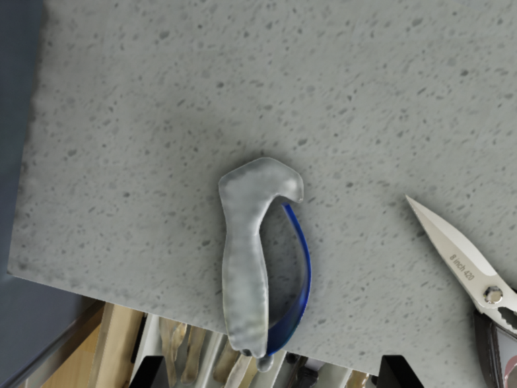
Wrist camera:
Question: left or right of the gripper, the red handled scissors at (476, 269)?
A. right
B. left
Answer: A

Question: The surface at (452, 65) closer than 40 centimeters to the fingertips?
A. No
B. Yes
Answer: B

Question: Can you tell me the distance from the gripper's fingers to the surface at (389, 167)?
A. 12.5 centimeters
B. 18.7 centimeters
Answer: A

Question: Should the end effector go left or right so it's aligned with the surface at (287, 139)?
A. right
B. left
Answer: A

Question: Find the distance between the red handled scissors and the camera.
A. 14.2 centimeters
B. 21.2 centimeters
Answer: A

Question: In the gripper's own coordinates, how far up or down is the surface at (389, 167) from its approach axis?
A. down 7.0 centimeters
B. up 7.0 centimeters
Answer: B

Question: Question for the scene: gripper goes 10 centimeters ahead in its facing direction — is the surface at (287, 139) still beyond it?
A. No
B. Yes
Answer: A

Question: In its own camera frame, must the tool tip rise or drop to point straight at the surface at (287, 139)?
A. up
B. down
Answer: A

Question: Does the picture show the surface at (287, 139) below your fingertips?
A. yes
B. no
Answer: B

